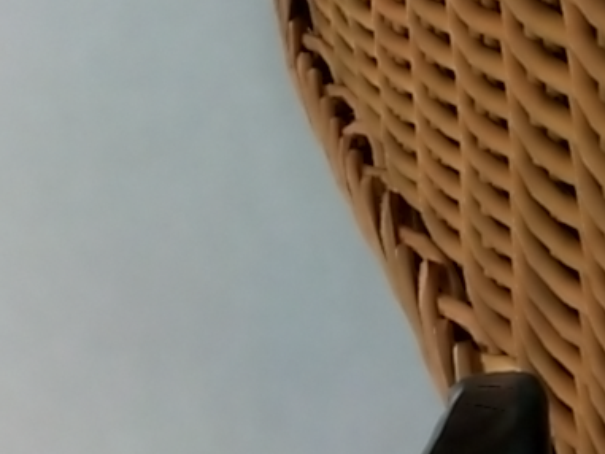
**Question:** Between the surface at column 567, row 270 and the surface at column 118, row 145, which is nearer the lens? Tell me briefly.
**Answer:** That would be the surface at column 567, row 270.

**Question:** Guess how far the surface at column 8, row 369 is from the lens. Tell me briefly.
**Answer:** I'd say 0.395 m.

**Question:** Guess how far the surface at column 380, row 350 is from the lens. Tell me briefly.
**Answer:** Maybe 0.389 m.

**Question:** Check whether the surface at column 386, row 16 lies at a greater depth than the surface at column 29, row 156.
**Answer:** No.

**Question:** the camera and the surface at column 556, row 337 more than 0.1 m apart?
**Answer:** Yes.

